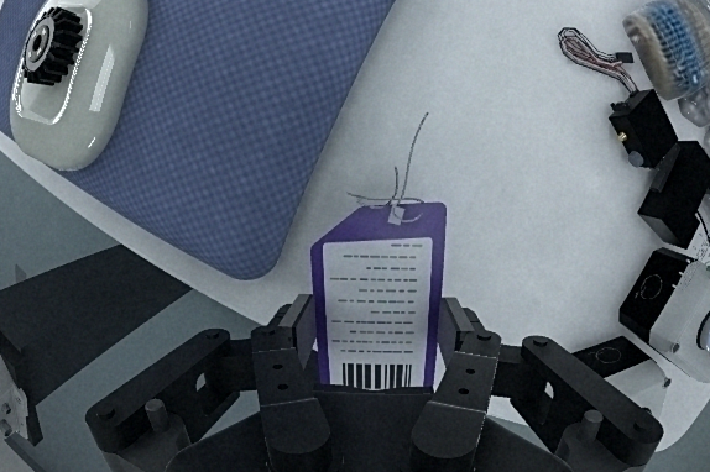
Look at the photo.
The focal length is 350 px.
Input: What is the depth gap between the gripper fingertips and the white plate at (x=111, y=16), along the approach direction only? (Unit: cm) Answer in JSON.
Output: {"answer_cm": 1.9}
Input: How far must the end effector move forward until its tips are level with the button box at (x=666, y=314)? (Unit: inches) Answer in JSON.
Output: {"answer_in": 0.9}
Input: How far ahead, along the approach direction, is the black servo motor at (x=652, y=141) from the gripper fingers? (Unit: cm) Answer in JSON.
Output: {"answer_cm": 4.4}
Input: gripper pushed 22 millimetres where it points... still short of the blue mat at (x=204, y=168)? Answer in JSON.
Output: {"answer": true}
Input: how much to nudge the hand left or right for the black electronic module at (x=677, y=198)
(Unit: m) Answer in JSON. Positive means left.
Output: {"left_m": -0.205}
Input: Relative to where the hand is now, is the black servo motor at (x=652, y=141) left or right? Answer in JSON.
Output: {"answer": "right"}
